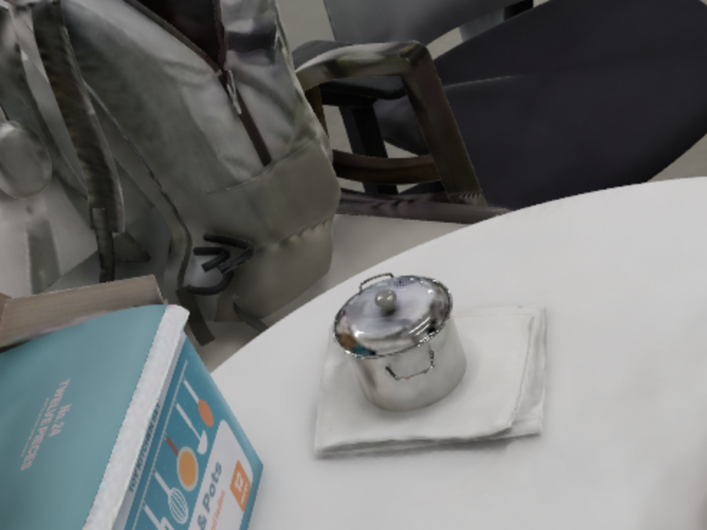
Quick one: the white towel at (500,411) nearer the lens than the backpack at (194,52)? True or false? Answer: True.
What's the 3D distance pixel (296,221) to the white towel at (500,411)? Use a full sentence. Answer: The Euclidean distance from pixel (296,221) to the white towel at (500,411) measures 586 millimetres.
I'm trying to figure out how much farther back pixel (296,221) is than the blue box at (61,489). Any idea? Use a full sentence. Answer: Pixel (296,221) is farther from the camera than the blue box at (61,489) by 707 millimetres.
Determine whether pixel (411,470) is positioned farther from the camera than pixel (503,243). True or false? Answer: False.
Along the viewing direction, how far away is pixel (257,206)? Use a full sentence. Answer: The estimated depth of pixel (257,206) from the camera is 1375 millimetres.
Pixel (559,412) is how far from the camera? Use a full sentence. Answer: Pixel (559,412) has a depth from the camera of 887 millimetres.
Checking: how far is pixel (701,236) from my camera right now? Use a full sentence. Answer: The distance between the lens and pixel (701,236) is 1003 millimetres.
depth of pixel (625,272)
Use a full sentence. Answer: Measured from the camera, pixel (625,272) is 996 millimetres away.
